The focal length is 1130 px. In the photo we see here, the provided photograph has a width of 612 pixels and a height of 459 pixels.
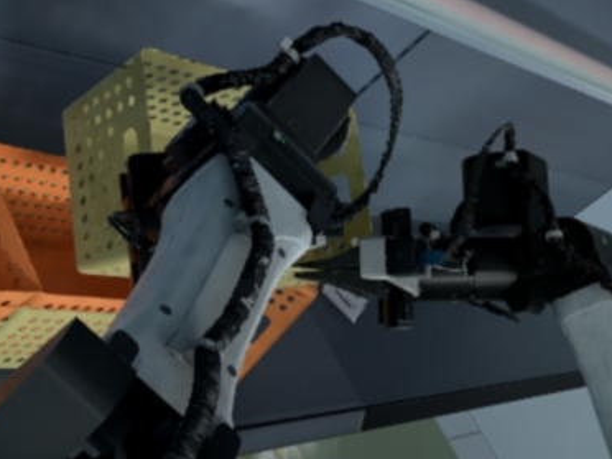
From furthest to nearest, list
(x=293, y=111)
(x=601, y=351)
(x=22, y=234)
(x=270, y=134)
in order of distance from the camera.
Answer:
(x=22, y=234), (x=601, y=351), (x=293, y=111), (x=270, y=134)

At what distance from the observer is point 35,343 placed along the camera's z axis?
3.328 feet

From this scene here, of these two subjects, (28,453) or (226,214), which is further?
(226,214)

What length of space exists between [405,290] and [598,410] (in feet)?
0.60

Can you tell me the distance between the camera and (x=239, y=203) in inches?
20.52

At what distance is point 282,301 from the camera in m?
1.23

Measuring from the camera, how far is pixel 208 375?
1.306 ft

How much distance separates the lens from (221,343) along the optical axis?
0.42 m

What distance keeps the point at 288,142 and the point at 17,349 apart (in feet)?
1.69

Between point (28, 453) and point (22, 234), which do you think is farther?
point (22, 234)

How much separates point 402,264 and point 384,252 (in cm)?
1.7

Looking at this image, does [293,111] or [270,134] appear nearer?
[270,134]

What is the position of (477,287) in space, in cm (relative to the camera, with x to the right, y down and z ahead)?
(14.7, 4.9, 97.2)

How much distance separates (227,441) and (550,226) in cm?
55.3

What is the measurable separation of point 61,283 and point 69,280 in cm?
1.5

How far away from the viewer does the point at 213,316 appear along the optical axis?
45.3 cm

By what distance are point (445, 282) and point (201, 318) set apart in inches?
21.51

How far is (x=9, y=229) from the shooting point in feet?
3.03

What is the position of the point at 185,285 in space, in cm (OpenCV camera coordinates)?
(-4.9, 2.3, 45.5)

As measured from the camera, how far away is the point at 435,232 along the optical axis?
2.976 ft

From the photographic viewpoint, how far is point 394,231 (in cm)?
96.4

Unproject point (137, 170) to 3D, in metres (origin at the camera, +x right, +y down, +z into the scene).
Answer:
(-0.110, -0.039, 0.738)

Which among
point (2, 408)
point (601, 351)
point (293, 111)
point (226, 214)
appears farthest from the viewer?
point (601, 351)
